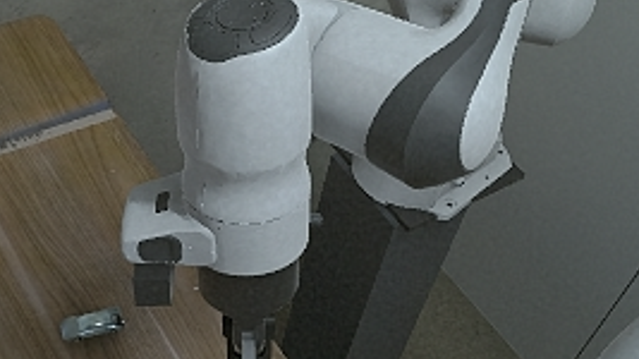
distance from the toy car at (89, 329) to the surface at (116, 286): 2.9 inches
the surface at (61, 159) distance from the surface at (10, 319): 9.7 inches
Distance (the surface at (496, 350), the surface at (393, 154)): 65.9 inches
